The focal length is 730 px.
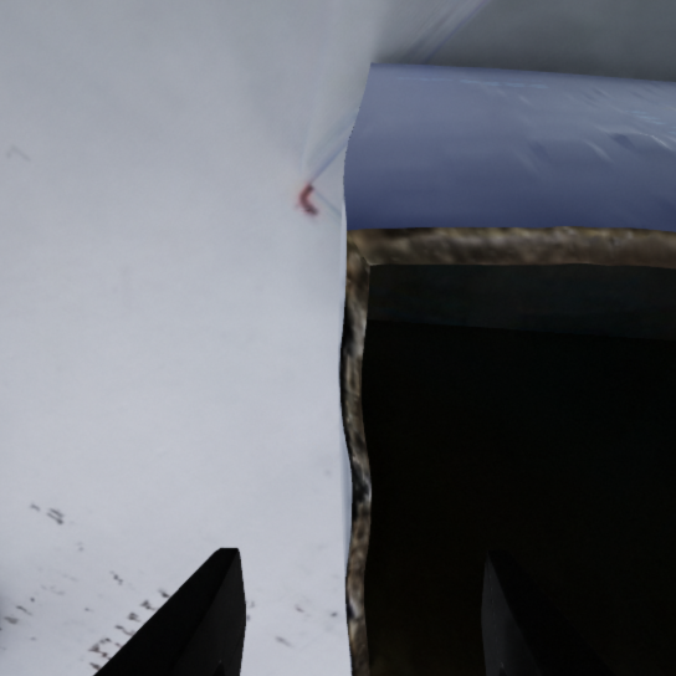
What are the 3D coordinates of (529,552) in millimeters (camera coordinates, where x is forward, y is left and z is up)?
(169, -45, -50)

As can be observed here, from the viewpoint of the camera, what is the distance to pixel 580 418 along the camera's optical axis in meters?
0.227

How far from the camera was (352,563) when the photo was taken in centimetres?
12.2

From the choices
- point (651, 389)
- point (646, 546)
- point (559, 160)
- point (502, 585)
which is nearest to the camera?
point (502, 585)

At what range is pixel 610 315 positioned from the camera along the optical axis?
0.267 m

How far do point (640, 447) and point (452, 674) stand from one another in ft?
0.351

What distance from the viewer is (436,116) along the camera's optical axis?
15.9cm

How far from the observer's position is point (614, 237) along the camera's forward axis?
88 mm

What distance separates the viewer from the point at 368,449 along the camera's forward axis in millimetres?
198

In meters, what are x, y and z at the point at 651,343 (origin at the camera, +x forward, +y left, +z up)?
(0.268, -0.117, -0.002)

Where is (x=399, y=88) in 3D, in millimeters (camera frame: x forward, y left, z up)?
(194, -17, 67)

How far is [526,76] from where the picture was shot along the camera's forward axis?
22.1 cm

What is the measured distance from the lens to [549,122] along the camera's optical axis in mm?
152

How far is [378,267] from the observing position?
0.857 ft

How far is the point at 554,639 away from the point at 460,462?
12.1cm

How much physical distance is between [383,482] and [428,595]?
0.118 ft

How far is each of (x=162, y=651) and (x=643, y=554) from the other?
0.443ft

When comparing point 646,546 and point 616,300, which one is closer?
point 646,546

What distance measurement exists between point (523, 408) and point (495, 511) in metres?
0.056

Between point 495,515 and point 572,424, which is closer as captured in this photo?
point 495,515

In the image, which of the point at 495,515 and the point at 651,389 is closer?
the point at 495,515

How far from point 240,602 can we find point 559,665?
0.049 metres

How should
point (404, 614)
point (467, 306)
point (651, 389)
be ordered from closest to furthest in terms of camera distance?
1. point (404, 614)
2. point (651, 389)
3. point (467, 306)
